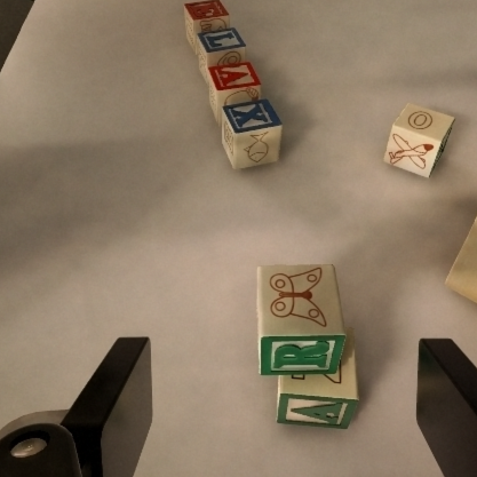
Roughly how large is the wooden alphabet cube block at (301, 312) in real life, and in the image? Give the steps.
Actual size ≈ 4.1 cm
Endpoints: (301, 265), (301, 375)
Apparent size = 375 - 265 = 110 px
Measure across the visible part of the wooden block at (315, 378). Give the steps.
Actual size ≈ 3.0 cm
Endpoints: (279, 378), (356, 378)
Apparent size = 356 - 279 = 77 px
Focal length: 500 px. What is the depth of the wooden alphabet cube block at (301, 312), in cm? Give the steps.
Distance from the camera = focal length · actual size / apparent size = 500 · 4.1 / 110 = 18.6 cm
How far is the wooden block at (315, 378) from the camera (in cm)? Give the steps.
Distance from the camera = focal length · actual size / apparent size = 500 · 3.0 / 77 = 19.5 cm
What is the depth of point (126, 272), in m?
0.26
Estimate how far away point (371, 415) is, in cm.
21.3
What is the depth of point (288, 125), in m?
0.35
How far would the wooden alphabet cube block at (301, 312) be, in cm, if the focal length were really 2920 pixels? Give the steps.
Distance from the camera = focal length · actual size / apparent size = 2920 · 4.1 / 110 = 108.8 cm
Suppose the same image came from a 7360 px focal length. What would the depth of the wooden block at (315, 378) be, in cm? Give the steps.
Distance from the camera = focal length · actual size / apparent size = 7360 · 3.0 / 77 = 286.8 cm
